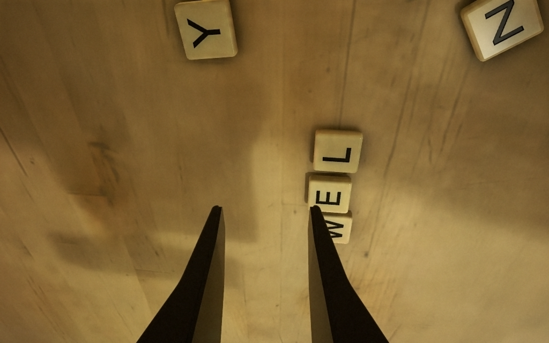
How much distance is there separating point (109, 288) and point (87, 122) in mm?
134

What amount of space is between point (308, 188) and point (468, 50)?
0.08m

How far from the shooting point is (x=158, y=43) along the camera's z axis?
13.2cm

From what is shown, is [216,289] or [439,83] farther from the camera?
[439,83]

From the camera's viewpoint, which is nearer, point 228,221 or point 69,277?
point 228,221

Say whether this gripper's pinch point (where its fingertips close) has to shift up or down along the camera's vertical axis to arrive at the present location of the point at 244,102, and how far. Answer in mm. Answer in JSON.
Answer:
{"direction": "up", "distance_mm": 44}

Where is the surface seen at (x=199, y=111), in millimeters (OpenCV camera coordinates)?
(-32, -26, 147)

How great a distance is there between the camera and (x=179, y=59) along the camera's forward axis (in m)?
0.13

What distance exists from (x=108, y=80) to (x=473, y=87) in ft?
0.47

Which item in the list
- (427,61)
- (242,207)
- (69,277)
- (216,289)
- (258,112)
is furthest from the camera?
(69,277)

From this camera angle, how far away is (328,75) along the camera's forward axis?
13.1cm

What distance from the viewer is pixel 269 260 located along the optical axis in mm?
200

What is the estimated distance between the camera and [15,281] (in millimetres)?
249

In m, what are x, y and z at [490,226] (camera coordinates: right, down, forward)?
(0.103, 0.026, 0.165)

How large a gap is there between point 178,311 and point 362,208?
10.9cm

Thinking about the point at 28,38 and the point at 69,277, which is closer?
the point at 28,38

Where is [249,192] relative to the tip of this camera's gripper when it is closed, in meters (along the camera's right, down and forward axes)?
(-0.010, -0.005, 0.057)

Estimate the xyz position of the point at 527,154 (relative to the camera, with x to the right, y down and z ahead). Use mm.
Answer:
(102, -7, 140)

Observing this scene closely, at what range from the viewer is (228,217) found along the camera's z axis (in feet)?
0.60

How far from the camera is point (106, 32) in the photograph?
13.2 cm

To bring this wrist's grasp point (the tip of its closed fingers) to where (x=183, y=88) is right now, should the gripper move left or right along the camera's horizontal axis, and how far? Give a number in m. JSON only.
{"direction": "left", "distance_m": 0.034}

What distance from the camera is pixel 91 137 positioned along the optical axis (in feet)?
0.53

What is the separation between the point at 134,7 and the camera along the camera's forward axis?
0.12m

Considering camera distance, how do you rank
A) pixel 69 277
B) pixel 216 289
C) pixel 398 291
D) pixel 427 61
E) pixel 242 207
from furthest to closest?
1. pixel 69 277
2. pixel 398 291
3. pixel 242 207
4. pixel 427 61
5. pixel 216 289

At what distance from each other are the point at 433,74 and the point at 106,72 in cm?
12.7

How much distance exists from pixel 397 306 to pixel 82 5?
0.22 meters

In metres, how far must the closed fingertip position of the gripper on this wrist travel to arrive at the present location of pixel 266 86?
0.05
